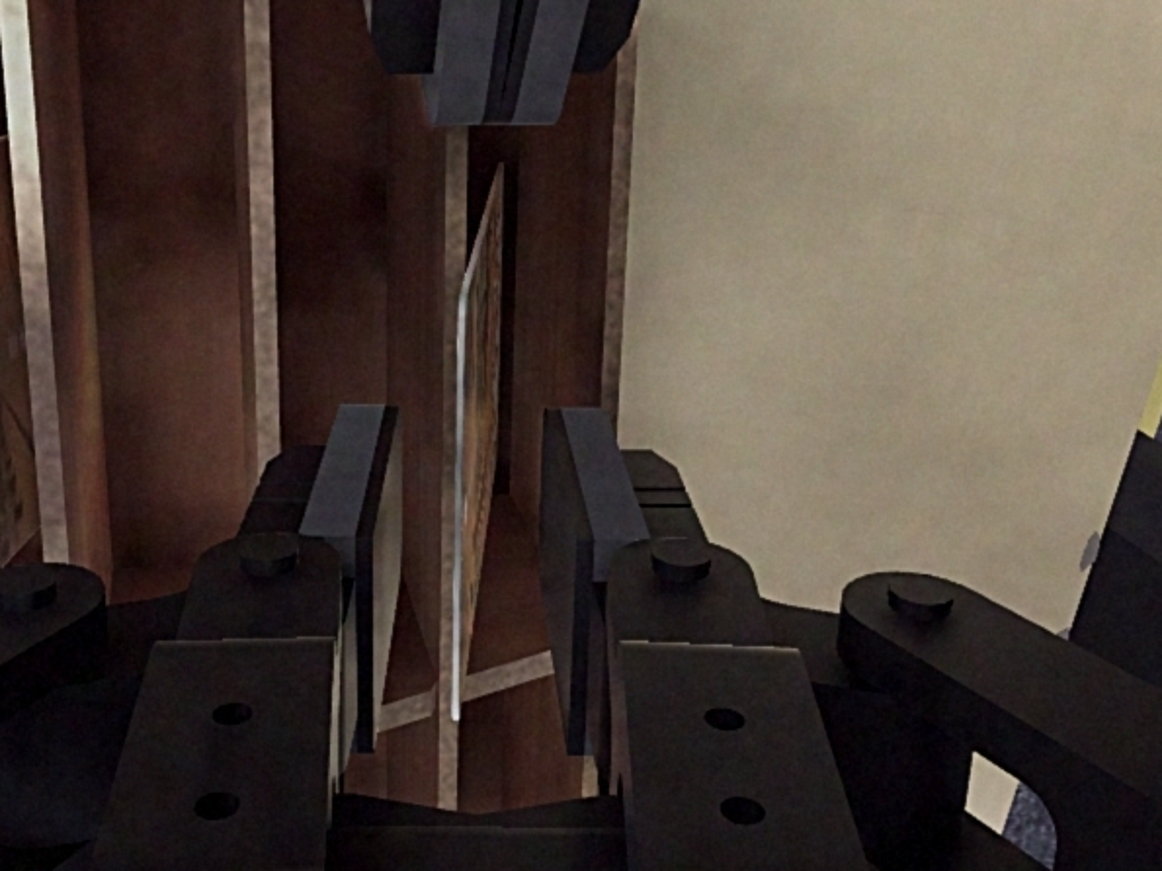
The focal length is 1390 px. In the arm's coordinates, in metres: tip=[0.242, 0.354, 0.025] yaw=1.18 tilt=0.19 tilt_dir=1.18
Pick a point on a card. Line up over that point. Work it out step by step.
Card: pixel (469, 479)
Going straight down, the gripper lands at: (462, 493)
Offset right in the image ≈ 0.003 m
Offset up in the image ≈ -0.003 m
Image right, in the arm's axes = (cos(yaw), sin(yaw)) = (cos(1.18), sin(1.18)) = (0.381, 0.925)
Image up, in the arm's axes = (-sin(yaw), cos(yaw)) = (-0.925, 0.381)
Move = offset right × image right + offset up × image up = 0.003 × (0.381, 0.925) + (-0.003) × (-0.925, 0.381) = (0.004, 0.002) m
Target = tip + move = (0.242, 0.354) + (0.004, 0.002) = (0.246, 0.356) m
Distance to move = √(0.004² + 0.002²) = 0.004 m
Lined up already (within 0.02 m)? 0.004 < 0.02, so yes
